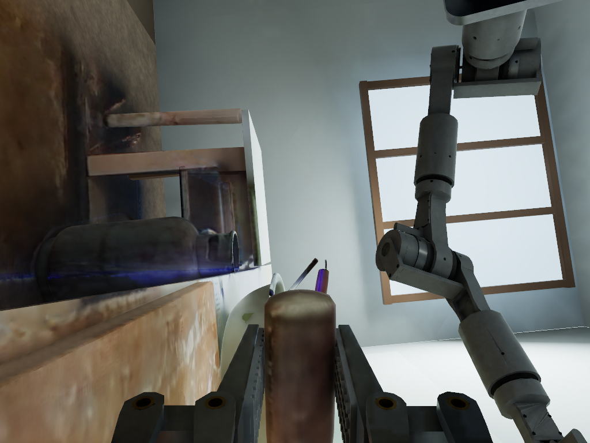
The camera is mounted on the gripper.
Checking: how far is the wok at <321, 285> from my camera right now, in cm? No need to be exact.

The camera is 105 cm from the wok at <321, 285>.

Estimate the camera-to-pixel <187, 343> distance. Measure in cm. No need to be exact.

Roughly 37 cm.

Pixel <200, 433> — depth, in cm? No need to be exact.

Pixel <200, 433> sits about 10 cm away.

